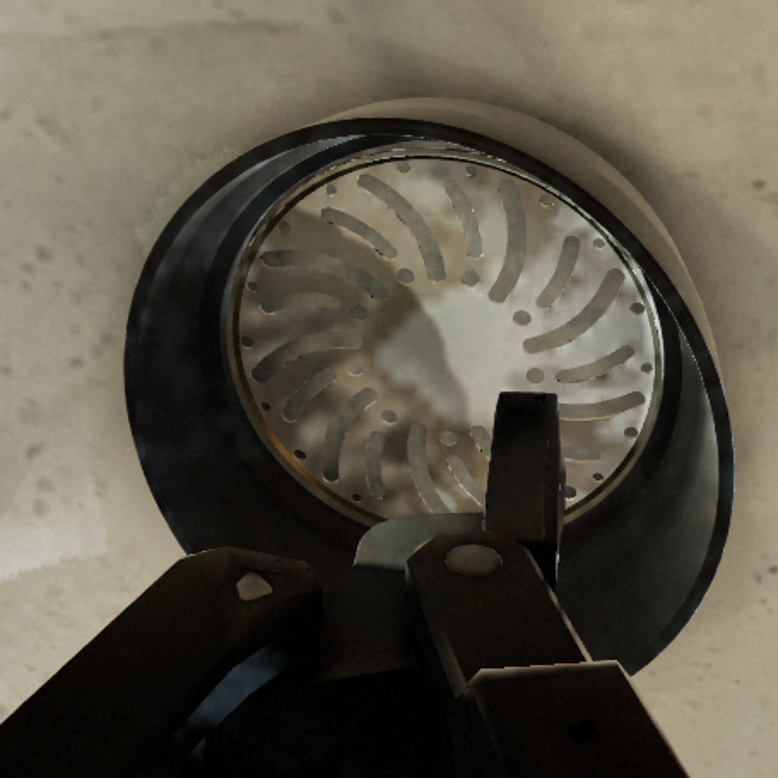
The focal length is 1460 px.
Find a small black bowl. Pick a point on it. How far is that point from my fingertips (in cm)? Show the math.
Where the fingertips would meet: at (721, 475), depth ≈ 17.4 cm
Small black bowl: at (609, 548), depth ≈ 22.5 cm
Ahead = object depth − fingertip depth = 22.5 − 17.4 = 5.1 cm
Right of the fingertips ≈ -0.9 cm
Down from the fingertips ≈ 1.7 cm
Distance = √(ahead² + right² + down²) = √(5.1² + (-0.9)² + 1.7²) = 5.5 cm
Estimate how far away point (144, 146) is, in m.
0.22
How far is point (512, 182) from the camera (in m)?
0.21
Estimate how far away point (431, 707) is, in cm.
12.2
